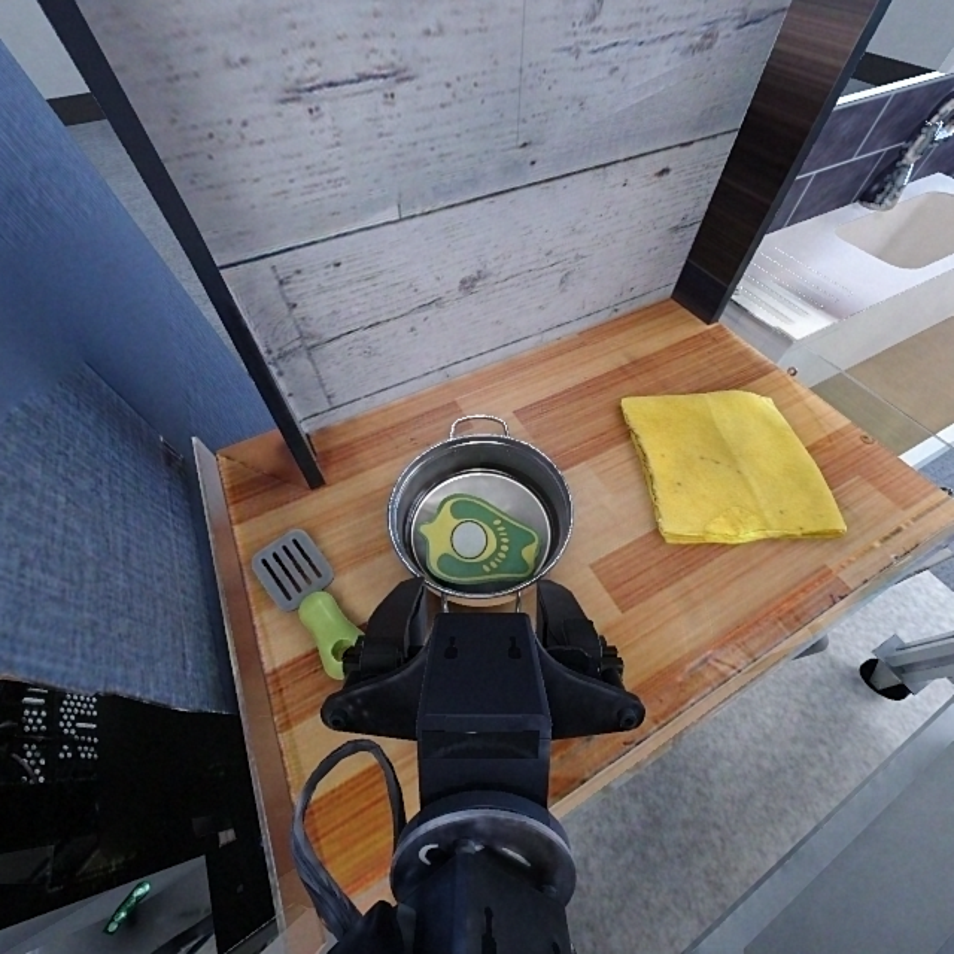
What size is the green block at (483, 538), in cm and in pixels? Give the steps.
True size ~ 6.3 cm
Endpoints: (423, 538), (541, 538)
Apparent size = 541 - 423 = 118 px
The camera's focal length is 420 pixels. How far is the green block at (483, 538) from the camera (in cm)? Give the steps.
Distance from the camera = focal length * true size / apparent size = 420 * 6.3 / 118 = 22.4 cm
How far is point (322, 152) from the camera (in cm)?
18.2
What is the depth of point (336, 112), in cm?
17.4
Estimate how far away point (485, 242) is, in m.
0.250
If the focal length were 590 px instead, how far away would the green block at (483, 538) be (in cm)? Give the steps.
Distance from the camera = focal length * true size / apparent size = 590 * 6.3 / 118 = 31.5 cm
